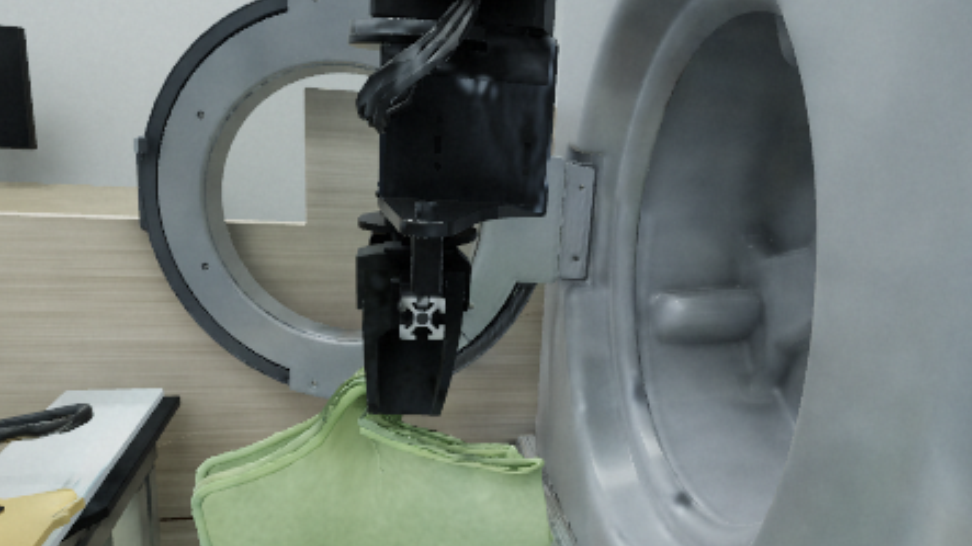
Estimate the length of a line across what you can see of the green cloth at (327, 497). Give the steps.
Actual size: about 10.3 cm
Edges: (191, 499), (544, 495)
Size in pixels = sqrt((544 - 191)^2 + (499 - 495)^2) = 353 px
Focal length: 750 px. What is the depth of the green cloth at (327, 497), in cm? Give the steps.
Distance = focal length * actual size / size in pixels = 750 * 10.3 / 353 = 21.9 cm
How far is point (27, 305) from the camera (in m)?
0.452
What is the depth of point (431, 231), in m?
0.165
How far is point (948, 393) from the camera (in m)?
0.149
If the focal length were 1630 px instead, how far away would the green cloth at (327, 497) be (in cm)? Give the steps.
Distance = focal length * actual size / size in pixels = 1630 * 10.3 / 353 = 47.6 cm
